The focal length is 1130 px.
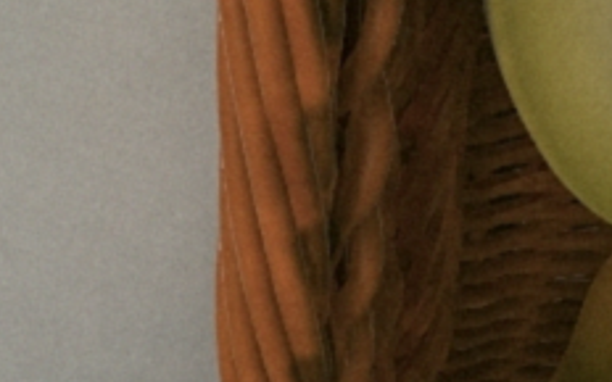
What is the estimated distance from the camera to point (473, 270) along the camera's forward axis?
0.167 meters

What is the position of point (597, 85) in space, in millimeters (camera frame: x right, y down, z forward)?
(29, -10, 111)

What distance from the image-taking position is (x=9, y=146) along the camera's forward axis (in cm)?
16.7

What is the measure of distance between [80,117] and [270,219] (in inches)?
3.29

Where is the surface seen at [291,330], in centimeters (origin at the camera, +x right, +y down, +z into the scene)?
(-0.1, 1.2, 9.7)

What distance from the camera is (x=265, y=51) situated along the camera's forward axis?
81 millimetres

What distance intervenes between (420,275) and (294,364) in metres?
0.056

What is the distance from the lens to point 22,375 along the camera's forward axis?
19.6 centimetres

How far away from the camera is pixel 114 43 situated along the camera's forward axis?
0.524 ft

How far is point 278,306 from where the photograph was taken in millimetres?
96

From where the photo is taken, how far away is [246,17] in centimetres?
8.2

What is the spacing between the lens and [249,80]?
84mm

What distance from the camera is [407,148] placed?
0.480 feet

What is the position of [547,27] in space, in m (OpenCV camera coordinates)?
(0.023, -0.015, 0.106)
